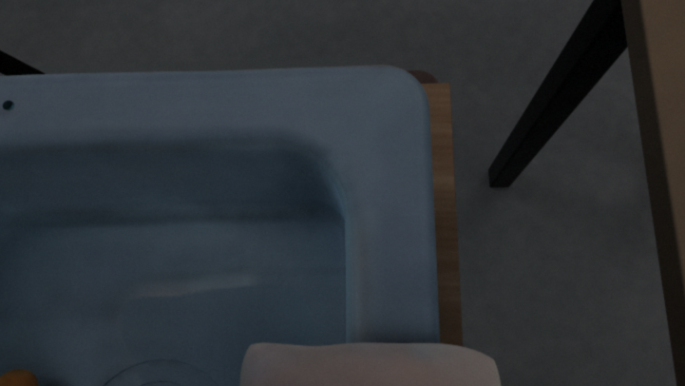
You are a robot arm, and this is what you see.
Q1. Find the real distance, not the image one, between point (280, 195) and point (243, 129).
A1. Around 4.4 centimetres.

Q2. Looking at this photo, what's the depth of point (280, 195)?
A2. Around 21.5 centimetres.

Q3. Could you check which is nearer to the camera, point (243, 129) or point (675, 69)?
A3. Point (243, 129).

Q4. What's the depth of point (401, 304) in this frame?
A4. Around 15.9 centimetres.

